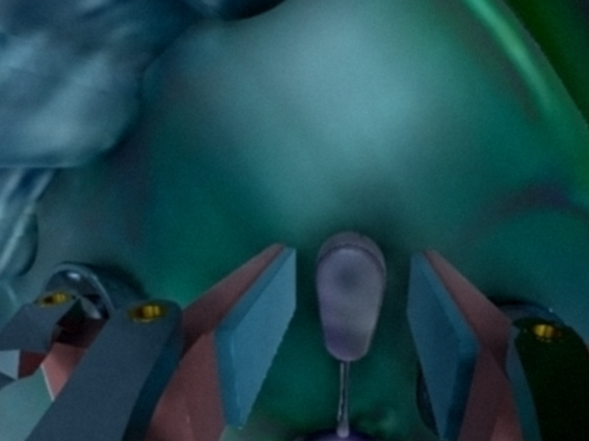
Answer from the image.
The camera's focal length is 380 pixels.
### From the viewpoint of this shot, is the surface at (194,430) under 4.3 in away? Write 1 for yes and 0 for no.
1

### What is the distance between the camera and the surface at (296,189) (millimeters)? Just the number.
123

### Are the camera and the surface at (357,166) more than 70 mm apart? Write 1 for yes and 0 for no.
1

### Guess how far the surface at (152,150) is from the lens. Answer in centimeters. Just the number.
13.0

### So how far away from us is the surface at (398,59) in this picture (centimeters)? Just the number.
11.1

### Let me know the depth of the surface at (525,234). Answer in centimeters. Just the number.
11.3

